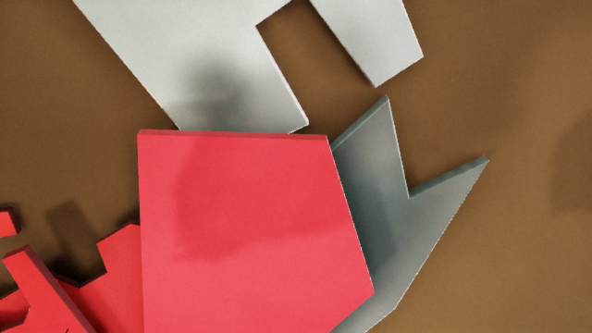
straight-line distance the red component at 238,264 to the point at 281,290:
0.4 in.
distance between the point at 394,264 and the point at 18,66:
3.3 in.
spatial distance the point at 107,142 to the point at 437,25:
2.6 in.
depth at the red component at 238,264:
4.6 in.
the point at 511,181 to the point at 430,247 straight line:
0.9 in.
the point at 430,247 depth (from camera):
4.9 in.
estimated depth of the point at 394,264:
4.9 in.
